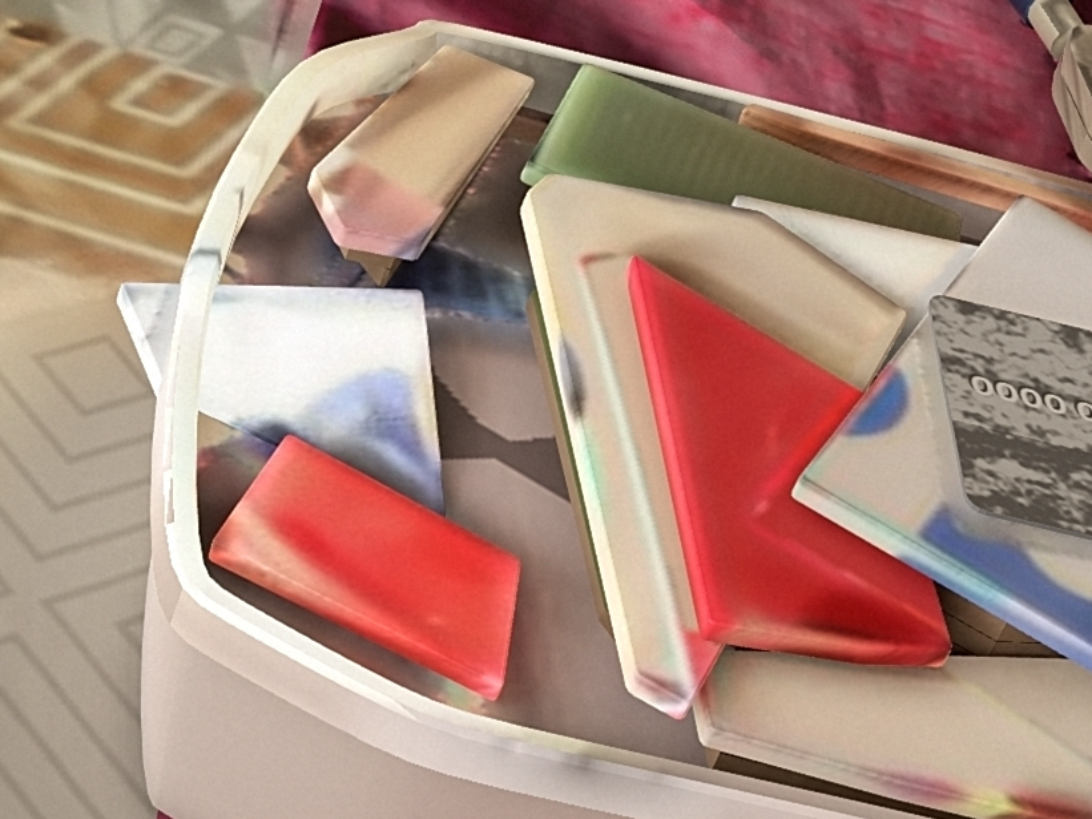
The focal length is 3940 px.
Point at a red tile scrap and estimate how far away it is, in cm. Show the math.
Position in the image: (345, 555)
Edges: (244, 494), (510, 627)
Size in pixels = √((510 - 244)² + (627 - 494)²) = 297 px
True size ≈ 4.3 cm
Depth = focal length × true size / size in pixels = 3940 × 4.3 / 297 = 57.0 cm
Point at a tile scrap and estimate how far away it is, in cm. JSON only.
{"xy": [432, 122], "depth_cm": 64.1}
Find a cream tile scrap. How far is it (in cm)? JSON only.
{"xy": [794, 293], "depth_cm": 62.4}
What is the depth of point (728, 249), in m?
0.63
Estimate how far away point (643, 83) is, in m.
0.67
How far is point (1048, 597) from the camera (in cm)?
57.8
